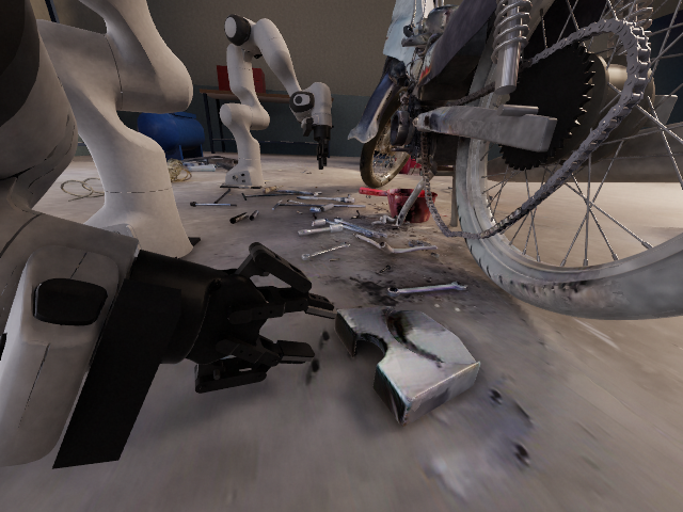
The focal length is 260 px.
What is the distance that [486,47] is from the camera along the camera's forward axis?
50.8cm

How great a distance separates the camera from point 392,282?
1.691 feet

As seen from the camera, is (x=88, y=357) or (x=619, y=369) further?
(x=619, y=369)

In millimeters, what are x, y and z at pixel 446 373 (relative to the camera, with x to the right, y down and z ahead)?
(106, 119, 267)

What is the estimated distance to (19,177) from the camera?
144 mm

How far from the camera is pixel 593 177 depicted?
1.440 ft

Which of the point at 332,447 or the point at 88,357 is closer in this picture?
the point at 88,357

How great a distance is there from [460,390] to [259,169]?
139.5 centimetres

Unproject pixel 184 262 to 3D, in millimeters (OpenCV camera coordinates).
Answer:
(-114, 5, 192)

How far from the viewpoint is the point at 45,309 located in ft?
0.35

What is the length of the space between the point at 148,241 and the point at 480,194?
0.68m

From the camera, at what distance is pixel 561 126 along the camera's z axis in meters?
0.32

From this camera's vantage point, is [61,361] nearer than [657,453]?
Yes

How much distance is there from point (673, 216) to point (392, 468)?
5.885 ft

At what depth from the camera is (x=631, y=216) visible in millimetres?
1159

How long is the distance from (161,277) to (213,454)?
0.16 meters

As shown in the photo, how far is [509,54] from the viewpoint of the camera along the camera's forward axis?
1.164 feet
